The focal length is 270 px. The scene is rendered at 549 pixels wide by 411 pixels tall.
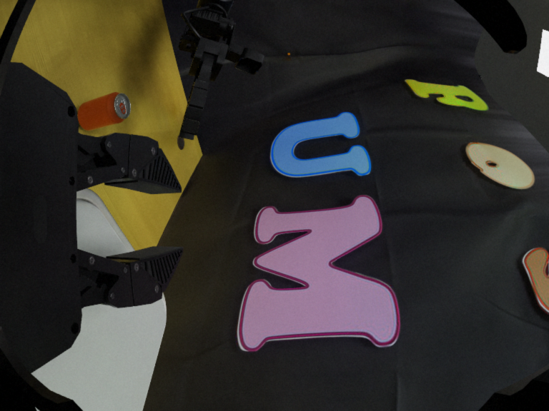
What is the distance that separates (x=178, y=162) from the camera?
3.096 ft

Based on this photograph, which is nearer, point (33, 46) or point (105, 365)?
point (105, 365)

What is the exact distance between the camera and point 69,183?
0.223 ft

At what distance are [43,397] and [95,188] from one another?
0.652m

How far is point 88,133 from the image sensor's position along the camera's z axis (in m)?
0.498

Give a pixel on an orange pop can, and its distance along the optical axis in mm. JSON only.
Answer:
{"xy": [106, 104], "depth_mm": 435}

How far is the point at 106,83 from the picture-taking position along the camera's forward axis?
0.539m

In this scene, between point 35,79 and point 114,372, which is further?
point 114,372

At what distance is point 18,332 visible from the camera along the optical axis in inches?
1.61

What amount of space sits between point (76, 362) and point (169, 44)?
1006 mm

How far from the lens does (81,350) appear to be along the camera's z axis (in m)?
0.155

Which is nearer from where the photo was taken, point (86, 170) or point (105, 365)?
point (86, 170)

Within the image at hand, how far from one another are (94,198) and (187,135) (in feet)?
0.928

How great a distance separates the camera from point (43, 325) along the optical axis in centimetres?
5.1

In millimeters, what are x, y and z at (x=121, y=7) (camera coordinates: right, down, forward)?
(-424, -551, 534)

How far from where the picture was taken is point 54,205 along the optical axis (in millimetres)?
61

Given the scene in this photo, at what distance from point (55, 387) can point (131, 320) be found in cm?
11.2

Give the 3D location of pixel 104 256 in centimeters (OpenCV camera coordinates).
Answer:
(-14.7, 4.4, 20.3)
